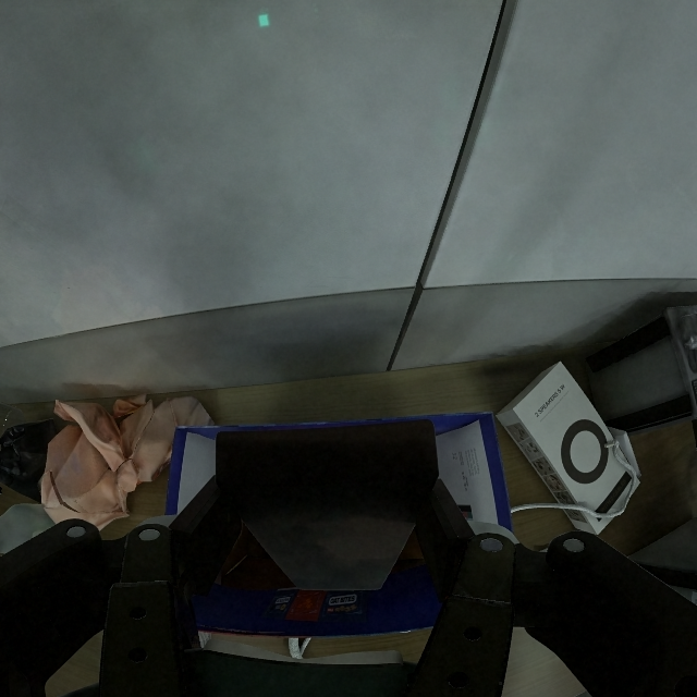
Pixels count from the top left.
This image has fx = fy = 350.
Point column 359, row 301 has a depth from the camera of 0.289 meters.
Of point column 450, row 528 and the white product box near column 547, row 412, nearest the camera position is point column 450, row 528.
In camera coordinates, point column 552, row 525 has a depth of 0.408 meters.
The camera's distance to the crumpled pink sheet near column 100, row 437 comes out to 0.361 meters.
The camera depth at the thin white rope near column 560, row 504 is 0.374 meters.
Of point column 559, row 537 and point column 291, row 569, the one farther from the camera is point column 291, row 569.
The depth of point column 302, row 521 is 0.108 meters.
